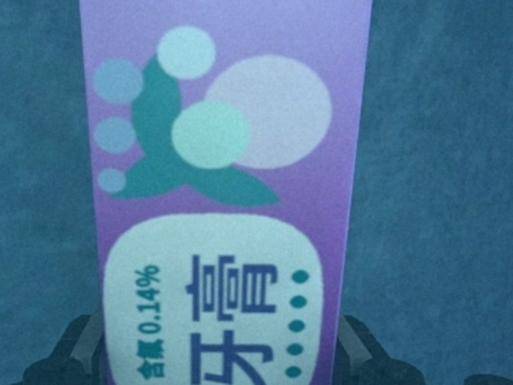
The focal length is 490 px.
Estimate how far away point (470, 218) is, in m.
0.436
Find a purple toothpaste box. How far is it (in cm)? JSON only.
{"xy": [200, 193], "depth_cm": 10.0}
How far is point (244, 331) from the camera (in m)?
0.111
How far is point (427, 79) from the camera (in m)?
0.395
